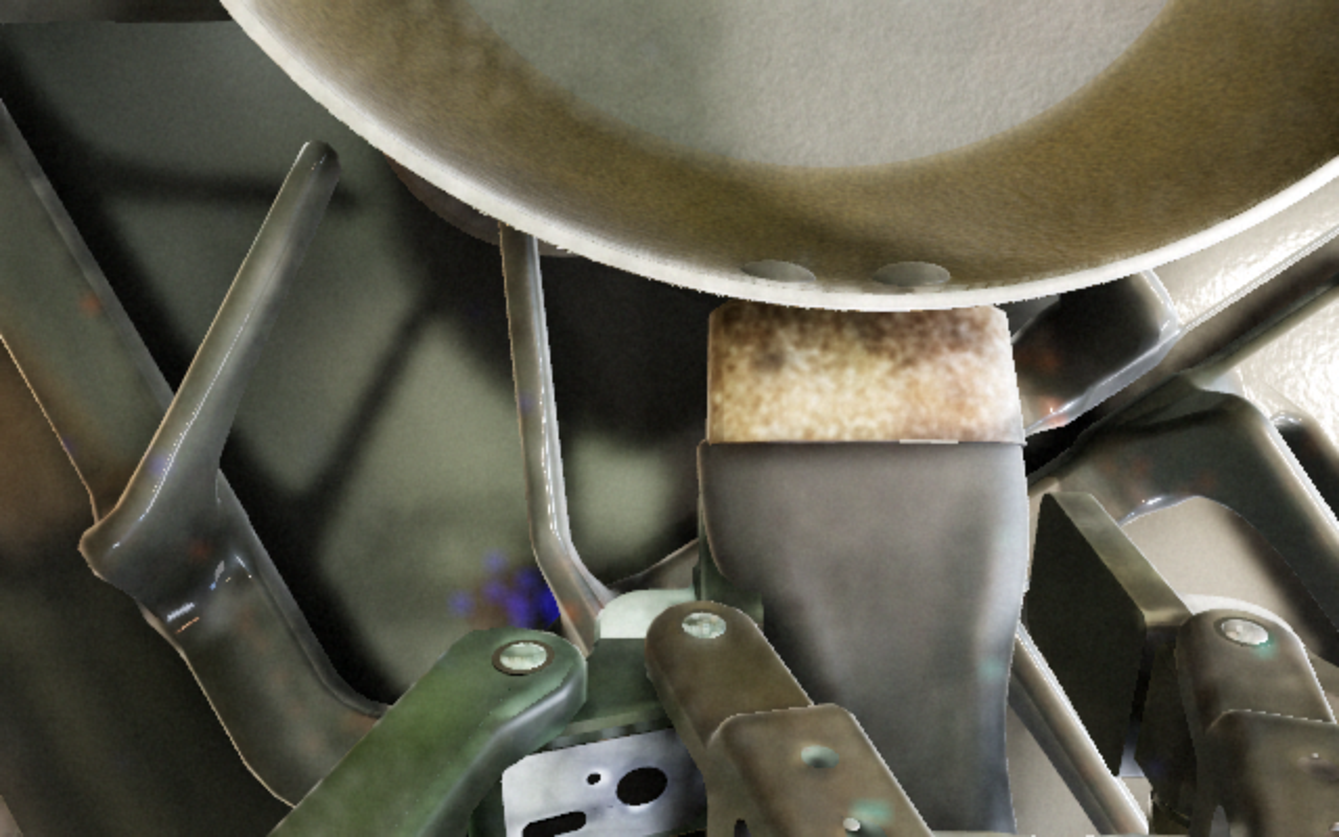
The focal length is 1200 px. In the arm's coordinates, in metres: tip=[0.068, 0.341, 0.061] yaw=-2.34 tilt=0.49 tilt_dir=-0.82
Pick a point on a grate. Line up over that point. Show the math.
Grate: pixel (153, 538)
Spot straight below the gripper: (843, 554)
Offset right in the picture ~ -0.109 m
Offset up in the picture ~ -0.001 m
Picture right, in the arm's axes = (cos(yaw), sin(yaw)) = (cos(-2.34), sin(-2.34)) = (-0.696, -0.718)
Picture up, in the arm's axes = (-sin(yaw), cos(yaw)) = (0.718, -0.696)
Move = offset right * picture right + offset up * picture up = -0.109 * (-0.696, -0.718) + (-0.001) * (0.718, -0.696) = (0.075, 0.079) m
Goal = tip + move = (0.068, 0.341) + (0.075, 0.079) = (0.143, 0.420) m
Length of the move = sqrt(0.075**2 + 0.079**2) = 0.109 m
Lined up before moving (within 0.02 m)? 0.109 >= 0.02, so no
